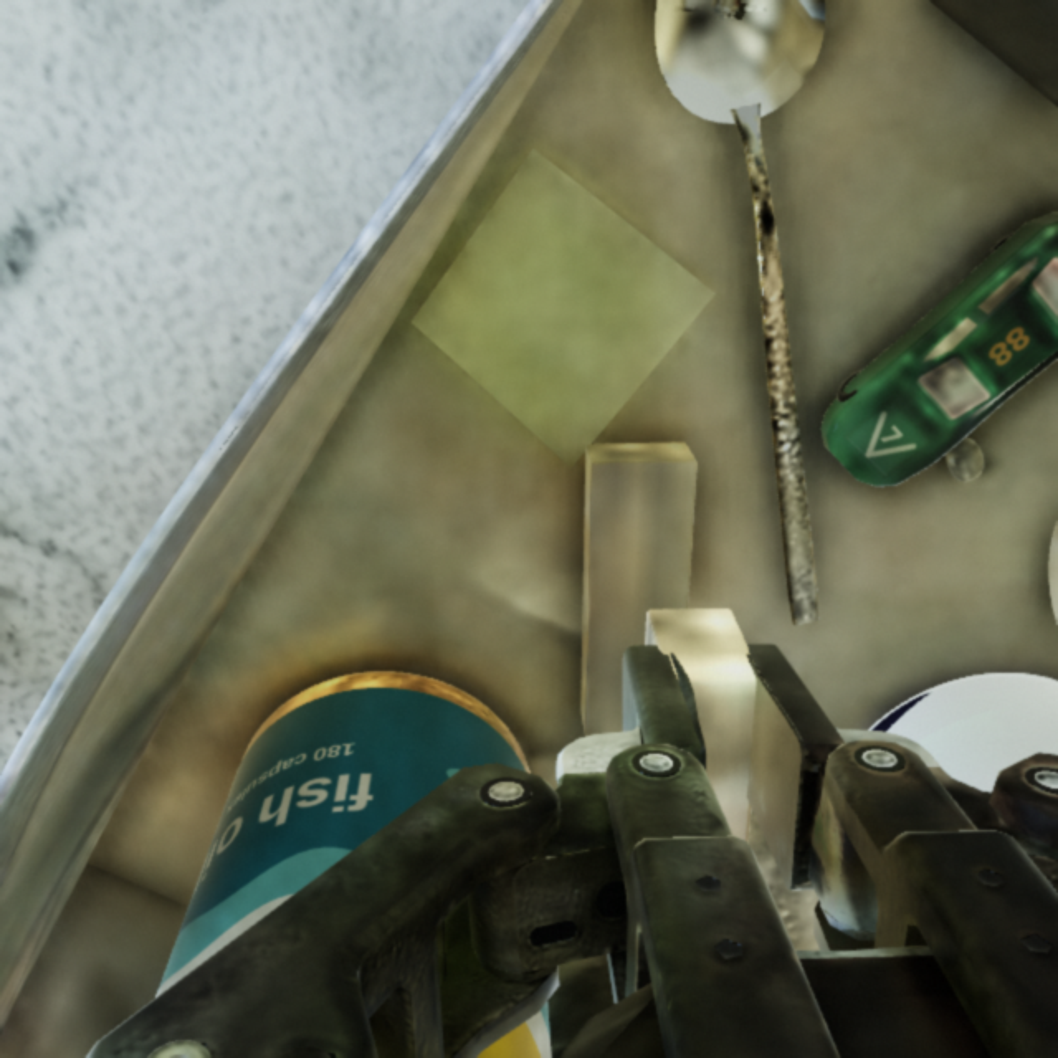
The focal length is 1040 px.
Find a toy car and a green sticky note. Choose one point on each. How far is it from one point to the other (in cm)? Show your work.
Toy car: pixel (946, 362), depth ~ 23.0 cm
Green sticky note: pixel (549, 323), depth ~ 23.7 cm
Gap across the image ~ 8.8 cm
Depth gap = 23.7 - 23.0 = 0.7 cm
Distance = sqrt(gap across the image**2 + depth gap**2) = sqrt(8.8**2 + 0.7**2) = 8.8 cm
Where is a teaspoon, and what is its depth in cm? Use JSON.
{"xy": [714, 50], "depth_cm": 21.6}
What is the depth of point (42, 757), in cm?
15.7
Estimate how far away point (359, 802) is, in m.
0.218
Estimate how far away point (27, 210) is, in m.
0.227
